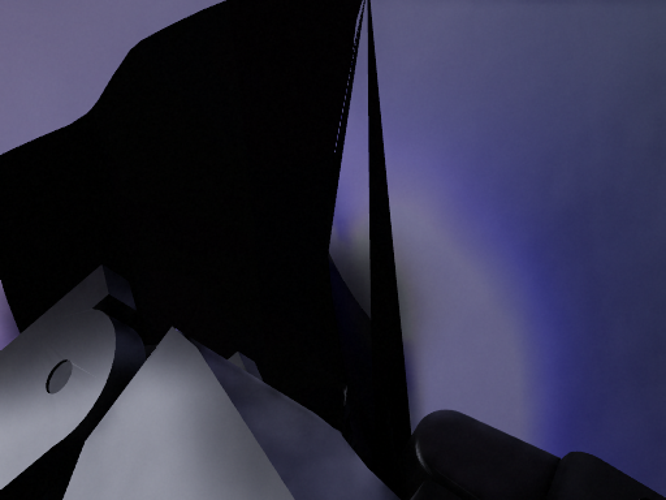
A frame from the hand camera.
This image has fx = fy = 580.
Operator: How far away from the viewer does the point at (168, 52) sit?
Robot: ~112 millimeters
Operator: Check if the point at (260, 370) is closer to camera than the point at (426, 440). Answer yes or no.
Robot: No
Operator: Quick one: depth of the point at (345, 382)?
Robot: ~116 millimeters
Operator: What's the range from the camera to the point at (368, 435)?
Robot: ~240 millimeters
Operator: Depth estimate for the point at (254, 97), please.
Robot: ~109 millimeters
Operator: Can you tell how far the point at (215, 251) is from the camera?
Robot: ~130 millimeters
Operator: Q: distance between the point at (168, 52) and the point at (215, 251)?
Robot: ~43 millimeters
